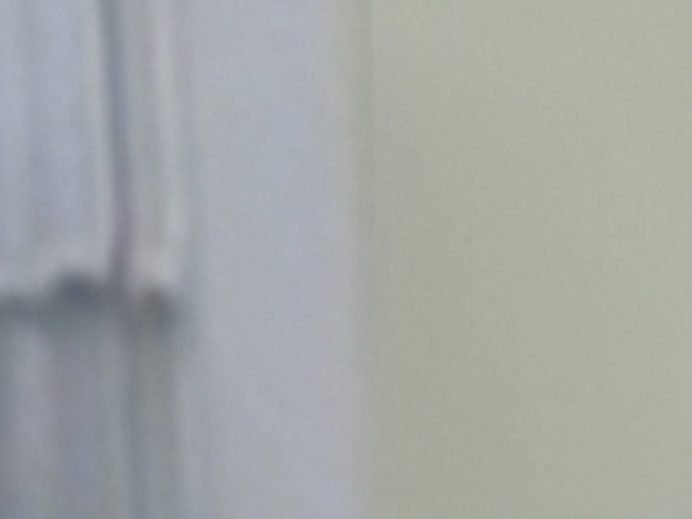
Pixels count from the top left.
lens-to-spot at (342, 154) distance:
83 millimetres
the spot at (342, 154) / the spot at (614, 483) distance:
24 millimetres
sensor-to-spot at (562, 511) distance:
93 millimetres
